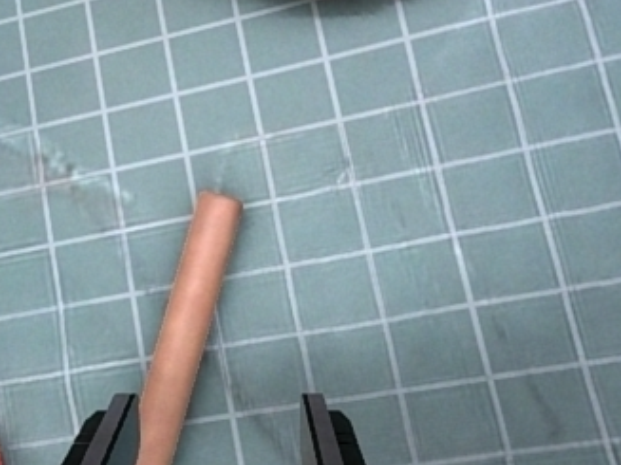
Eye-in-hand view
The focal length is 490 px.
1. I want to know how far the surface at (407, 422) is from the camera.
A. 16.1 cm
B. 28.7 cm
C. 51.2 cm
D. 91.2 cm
B.
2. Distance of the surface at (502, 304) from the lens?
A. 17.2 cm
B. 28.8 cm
B.
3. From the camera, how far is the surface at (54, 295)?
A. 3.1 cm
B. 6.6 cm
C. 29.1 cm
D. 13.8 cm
C.
